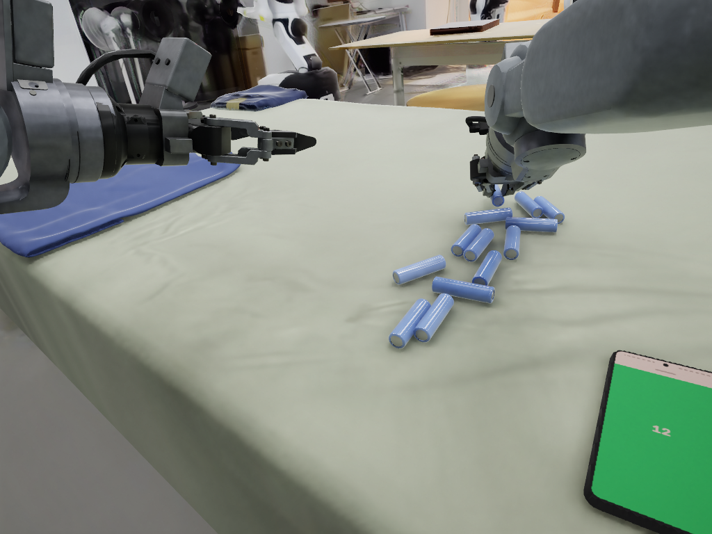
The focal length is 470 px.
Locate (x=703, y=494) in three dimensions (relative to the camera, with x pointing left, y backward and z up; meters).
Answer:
(-0.213, -0.288, -0.139)

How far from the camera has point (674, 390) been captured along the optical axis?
36.1cm

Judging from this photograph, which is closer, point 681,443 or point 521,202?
point 681,443

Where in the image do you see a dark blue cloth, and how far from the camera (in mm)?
[245,100], 1638 mm

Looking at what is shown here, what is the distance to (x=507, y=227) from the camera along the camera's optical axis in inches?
25.02

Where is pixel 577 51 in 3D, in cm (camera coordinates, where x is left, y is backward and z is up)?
(-12.2, -25.8, 11.9)

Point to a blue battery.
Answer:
(471, 254)

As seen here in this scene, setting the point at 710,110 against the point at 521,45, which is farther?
the point at 521,45

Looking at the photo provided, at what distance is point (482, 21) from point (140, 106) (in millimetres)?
1979

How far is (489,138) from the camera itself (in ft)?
1.61

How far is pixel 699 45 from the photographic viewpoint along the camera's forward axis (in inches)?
7.37

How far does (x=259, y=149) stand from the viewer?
411 mm

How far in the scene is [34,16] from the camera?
310 millimetres

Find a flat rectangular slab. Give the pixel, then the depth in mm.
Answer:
[491,23], 1953 mm

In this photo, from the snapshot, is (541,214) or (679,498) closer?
(679,498)

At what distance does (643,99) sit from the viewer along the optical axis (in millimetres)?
214

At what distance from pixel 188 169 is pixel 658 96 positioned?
3.174 feet

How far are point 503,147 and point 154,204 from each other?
0.64 m

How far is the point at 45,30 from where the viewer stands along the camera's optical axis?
0.32 meters

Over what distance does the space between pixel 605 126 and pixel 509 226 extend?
1.204ft
